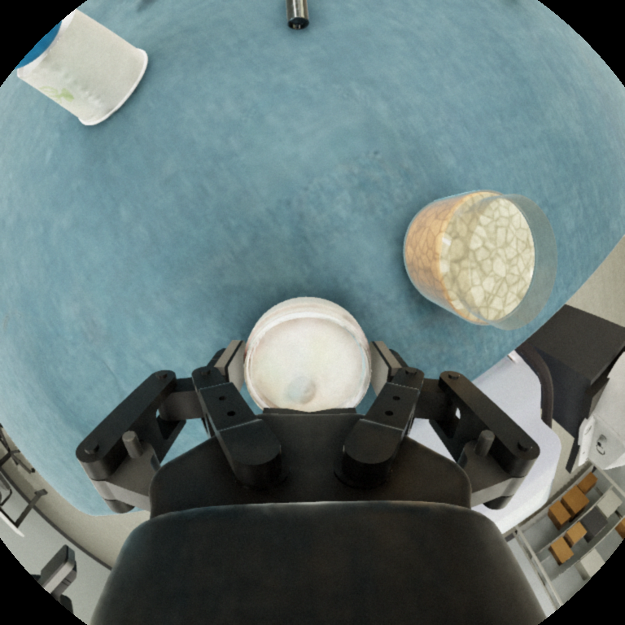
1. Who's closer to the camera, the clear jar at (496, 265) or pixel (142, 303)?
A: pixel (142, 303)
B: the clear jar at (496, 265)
B: the clear jar at (496, 265)
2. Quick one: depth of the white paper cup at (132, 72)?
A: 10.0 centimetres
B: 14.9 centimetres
A: 10.0 centimetres
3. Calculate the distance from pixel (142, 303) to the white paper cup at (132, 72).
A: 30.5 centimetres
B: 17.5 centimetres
B: 17.5 centimetres
